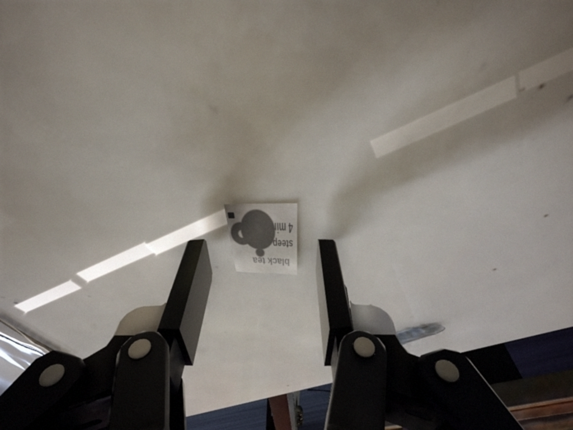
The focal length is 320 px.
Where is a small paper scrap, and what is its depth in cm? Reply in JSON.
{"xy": [256, 233], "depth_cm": 12.7}
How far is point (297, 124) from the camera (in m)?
0.100
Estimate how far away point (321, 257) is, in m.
0.108
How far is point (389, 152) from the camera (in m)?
0.107
